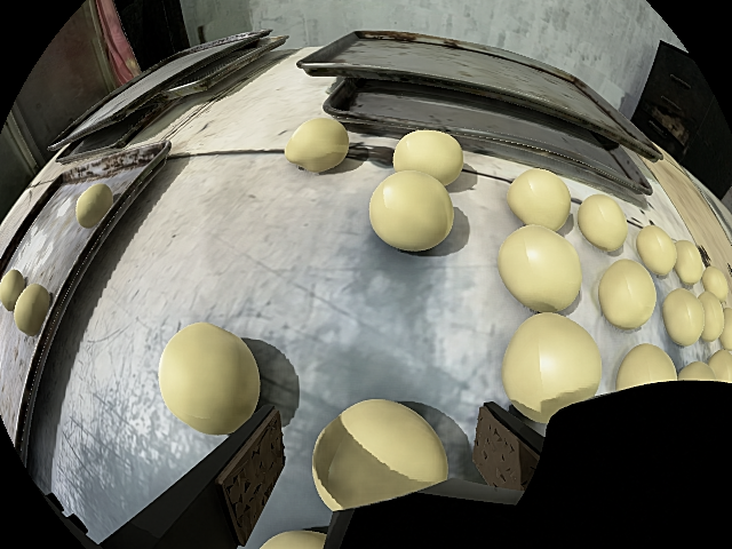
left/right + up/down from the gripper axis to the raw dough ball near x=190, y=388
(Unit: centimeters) 8.1 to the left, then 1.2 up
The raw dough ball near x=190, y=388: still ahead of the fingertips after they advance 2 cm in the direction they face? no
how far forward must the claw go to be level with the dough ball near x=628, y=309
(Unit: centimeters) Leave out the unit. 3.7
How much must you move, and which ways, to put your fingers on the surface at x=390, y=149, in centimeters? 1.9 to the right, then 19.7 up, then 15.3 forward
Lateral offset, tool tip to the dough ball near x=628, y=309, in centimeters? 17.7 to the right
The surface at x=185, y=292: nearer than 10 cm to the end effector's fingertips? no
